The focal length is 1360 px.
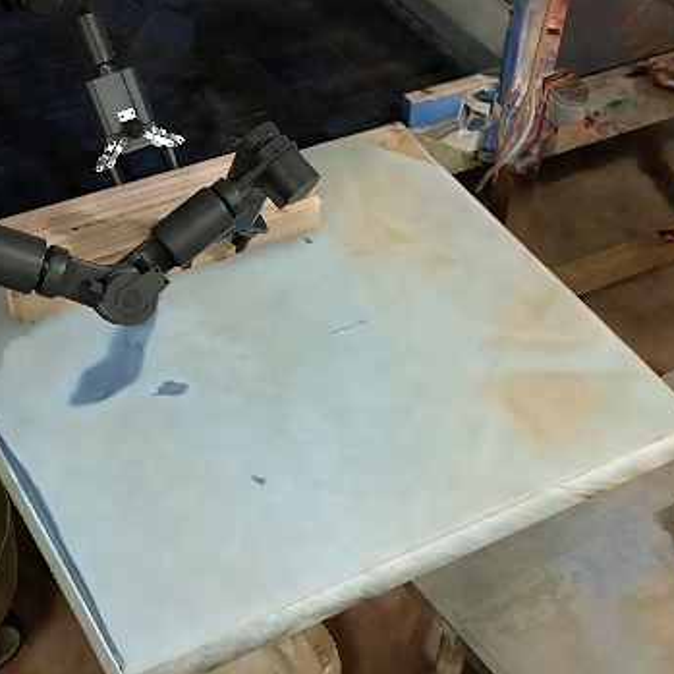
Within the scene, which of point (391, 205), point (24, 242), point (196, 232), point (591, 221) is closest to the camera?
point (24, 242)

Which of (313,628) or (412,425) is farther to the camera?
(313,628)

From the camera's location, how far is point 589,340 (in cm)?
209.2

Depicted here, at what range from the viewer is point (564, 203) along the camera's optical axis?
390.4cm

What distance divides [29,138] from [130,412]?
0.714 meters

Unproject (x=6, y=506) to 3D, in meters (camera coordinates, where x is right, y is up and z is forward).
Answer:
(-0.611, -0.315, 2.535)

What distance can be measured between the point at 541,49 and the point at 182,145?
0.655 meters

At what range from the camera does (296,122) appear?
2.499m

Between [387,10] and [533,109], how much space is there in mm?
512

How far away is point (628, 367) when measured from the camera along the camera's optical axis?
6.736 feet

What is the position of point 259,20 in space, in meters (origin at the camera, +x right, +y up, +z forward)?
(-0.156, 0.640, 2.756)

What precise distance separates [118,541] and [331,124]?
1.028 m

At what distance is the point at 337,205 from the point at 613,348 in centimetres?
53.2

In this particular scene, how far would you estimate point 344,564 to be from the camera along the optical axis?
1750 millimetres

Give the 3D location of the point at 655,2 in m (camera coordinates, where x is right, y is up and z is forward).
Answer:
(0.684, 0.718, 2.917)

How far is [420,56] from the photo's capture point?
269.3 centimetres

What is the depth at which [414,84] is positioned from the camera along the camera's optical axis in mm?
2620

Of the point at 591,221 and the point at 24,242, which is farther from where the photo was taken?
the point at 591,221

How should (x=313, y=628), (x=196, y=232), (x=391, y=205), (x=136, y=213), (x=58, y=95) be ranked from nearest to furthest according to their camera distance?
(x=196, y=232), (x=136, y=213), (x=391, y=205), (x=58, y=95), (x=313, y=628)

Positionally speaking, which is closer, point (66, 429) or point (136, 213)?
point (66, 429)

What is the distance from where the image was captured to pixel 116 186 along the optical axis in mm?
2200

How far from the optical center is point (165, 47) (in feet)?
8.721

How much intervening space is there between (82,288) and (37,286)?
5.4 centimetres
